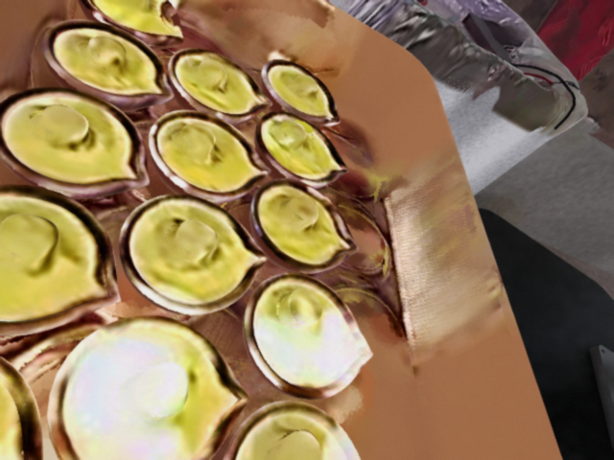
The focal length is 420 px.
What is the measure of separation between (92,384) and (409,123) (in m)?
0.337

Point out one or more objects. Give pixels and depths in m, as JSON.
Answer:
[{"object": "dark-rimmed yellow-green teardrop", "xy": [210, 147], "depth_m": 0.255}]

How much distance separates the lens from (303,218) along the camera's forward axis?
26.2 centimetres

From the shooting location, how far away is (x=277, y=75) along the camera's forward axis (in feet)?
1.162

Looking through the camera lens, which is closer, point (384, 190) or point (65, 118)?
point (65, 118)

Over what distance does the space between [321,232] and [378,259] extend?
73 millimetres

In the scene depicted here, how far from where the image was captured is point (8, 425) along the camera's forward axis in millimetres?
144

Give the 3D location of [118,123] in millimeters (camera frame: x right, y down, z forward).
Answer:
(-107, -61, 239)

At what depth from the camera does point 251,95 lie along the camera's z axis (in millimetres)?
320

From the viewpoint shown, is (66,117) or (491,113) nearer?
(66,117)

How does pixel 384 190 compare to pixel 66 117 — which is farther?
pixel 384 190

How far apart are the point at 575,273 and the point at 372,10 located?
58.7cm

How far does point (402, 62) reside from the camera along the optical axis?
41.5 cm

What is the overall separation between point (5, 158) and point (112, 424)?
5.06 inches

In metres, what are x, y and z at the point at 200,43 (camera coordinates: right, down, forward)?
(-0.092, -0.162, 0.365)

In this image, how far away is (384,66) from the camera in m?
0.418

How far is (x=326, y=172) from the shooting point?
314mm

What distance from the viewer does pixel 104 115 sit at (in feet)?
0.779
